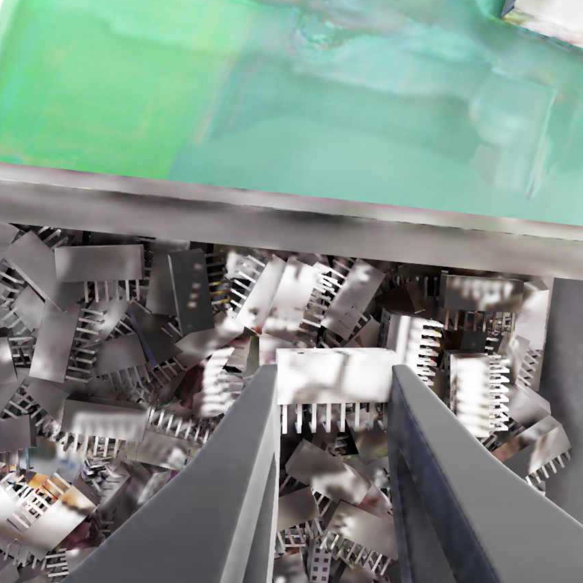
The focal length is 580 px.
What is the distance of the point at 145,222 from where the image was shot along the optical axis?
0.08m

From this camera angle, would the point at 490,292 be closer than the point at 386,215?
No

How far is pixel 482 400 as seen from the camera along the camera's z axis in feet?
0.48

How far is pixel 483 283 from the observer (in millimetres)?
147

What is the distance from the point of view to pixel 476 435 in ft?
0.48

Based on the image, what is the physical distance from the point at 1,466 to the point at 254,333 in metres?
0.08

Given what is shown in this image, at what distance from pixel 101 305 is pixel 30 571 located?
7.6cm

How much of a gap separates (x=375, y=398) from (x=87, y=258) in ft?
0.28

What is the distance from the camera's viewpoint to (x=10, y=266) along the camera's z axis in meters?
0.15

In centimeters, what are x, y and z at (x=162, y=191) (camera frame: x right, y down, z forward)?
(-1.6, -1.3, 7.3)

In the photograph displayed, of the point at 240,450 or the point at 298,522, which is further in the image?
the point at 298,522

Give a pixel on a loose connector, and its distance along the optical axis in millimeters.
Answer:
[371, 373], 99 millimeters

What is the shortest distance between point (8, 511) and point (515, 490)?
14.1 centimetres

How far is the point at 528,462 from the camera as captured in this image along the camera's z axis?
0.15 metres

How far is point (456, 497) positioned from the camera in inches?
2.40

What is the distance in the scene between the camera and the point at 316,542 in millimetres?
154

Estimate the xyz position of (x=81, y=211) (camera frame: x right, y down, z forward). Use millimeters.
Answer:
(-28, -11, 77)
